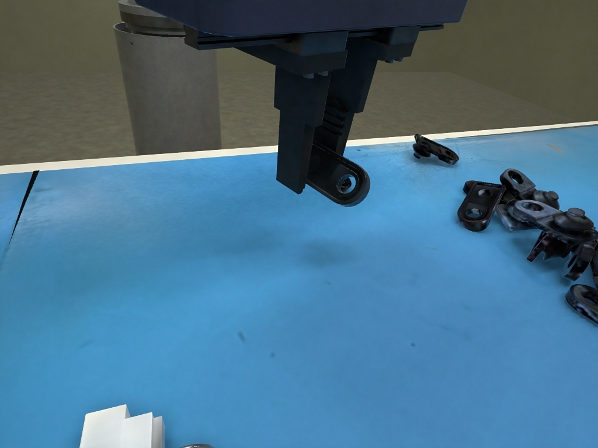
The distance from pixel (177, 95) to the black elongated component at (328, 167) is 50 cm.
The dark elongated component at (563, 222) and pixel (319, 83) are 16 cm apart.
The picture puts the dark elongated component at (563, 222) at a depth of 20 cm.
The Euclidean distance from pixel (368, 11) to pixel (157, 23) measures 53 cm.
